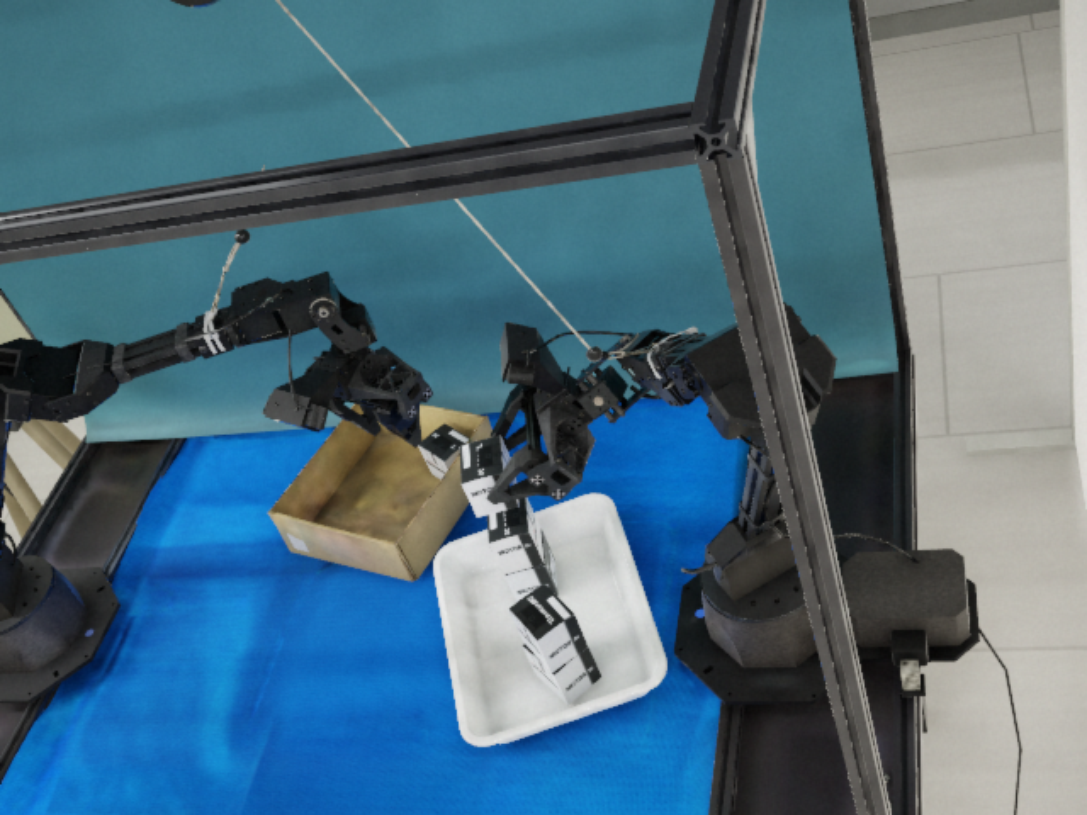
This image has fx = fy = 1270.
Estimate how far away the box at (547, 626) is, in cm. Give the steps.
Actual span: about 7.9 cm
Edge pixels: (525, 595), (571, 658)
Span in pixels = sqrt((571 - 525)^2 + (658 - 595)^2) = 78 px
Distance = focal length * actual span / span in pixels = 1270 * 7.9 / 78 = 128.6 cm
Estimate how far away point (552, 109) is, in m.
1.407
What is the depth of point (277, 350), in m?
1.751
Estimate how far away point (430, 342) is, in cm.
168.8
